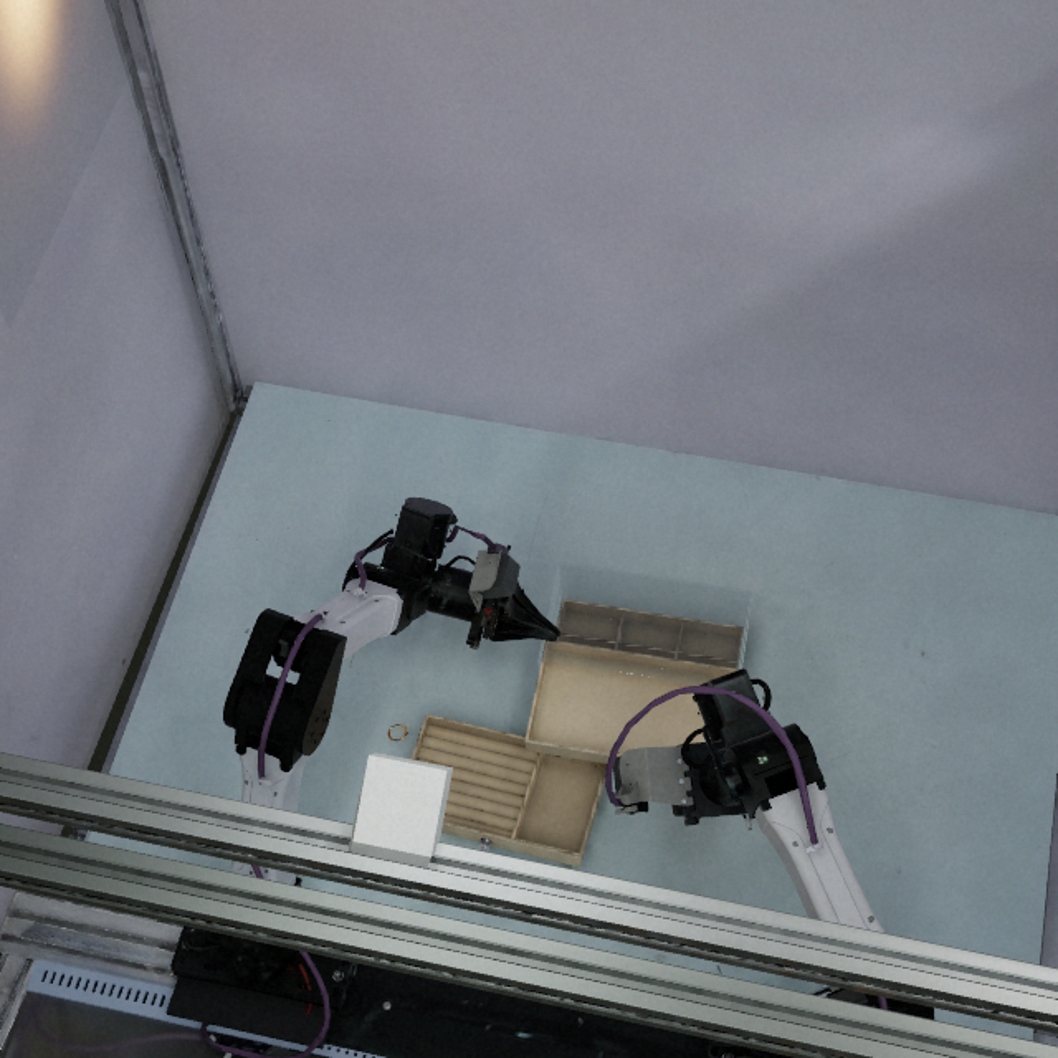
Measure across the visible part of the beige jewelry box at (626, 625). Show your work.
Physical size: about 23.5 cm
Opposite edges: (547, 614), (745, 643)
Size in pixels = sqrt((745 - 547)^2 + (643 - 614)^2) = 200 px
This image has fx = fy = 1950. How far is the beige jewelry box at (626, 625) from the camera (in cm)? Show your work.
Distance from the camera = focal length * physical size / size in pixels = 1950 * 23.5 / 200 = 229.1 cm
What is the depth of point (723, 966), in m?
2.172
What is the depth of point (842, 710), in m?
2.340
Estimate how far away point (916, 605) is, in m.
2.415
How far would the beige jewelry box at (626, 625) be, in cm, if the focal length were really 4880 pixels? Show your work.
Distance from the camera = focal length * physical size / size in pixels = 4880 * 23.5 / 200 = 573.4 cm
